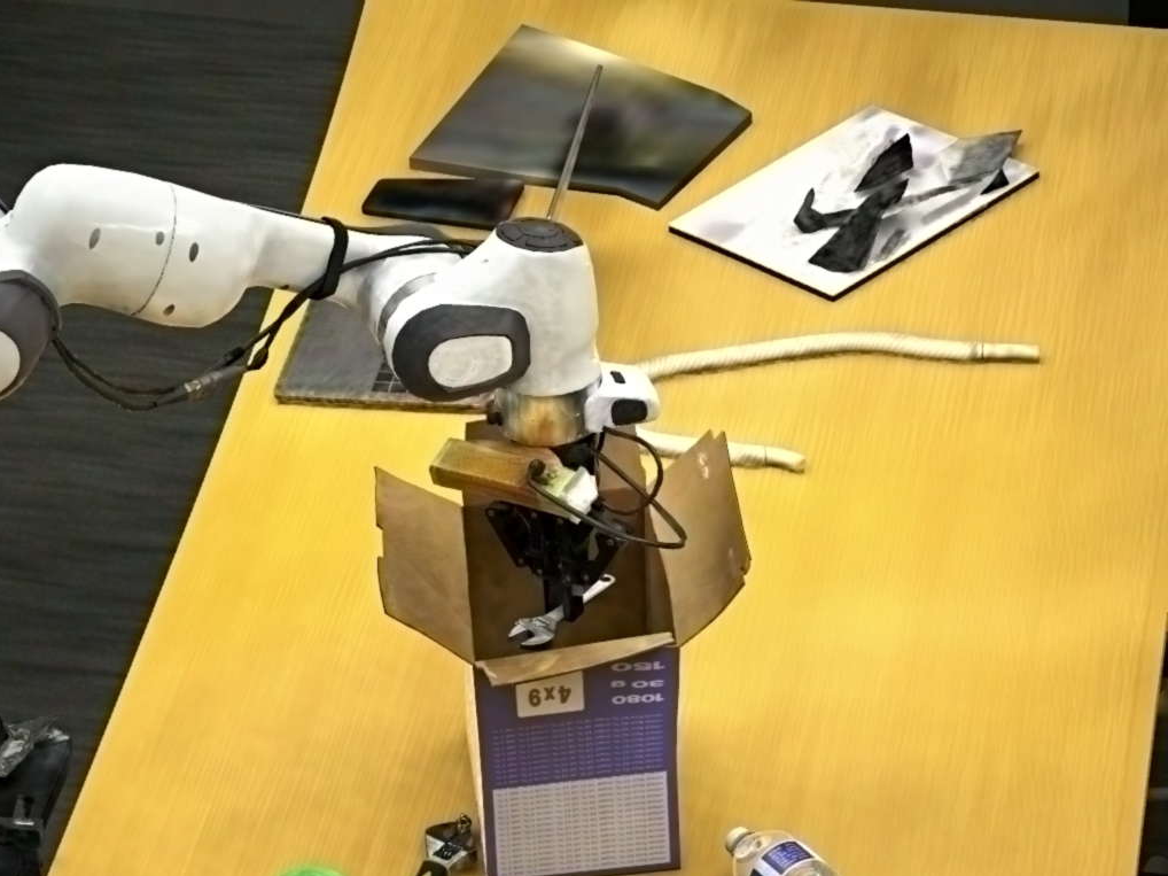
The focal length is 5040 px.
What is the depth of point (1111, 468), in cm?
476.4
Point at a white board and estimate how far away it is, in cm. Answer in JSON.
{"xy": [920, 172], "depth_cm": 524.5}
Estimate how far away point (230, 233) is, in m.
3.959
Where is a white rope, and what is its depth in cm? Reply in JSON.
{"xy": [973, 351], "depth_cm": 493.1}
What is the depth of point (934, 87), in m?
5.418
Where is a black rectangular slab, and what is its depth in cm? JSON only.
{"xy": [454, 208], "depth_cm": 523.6}
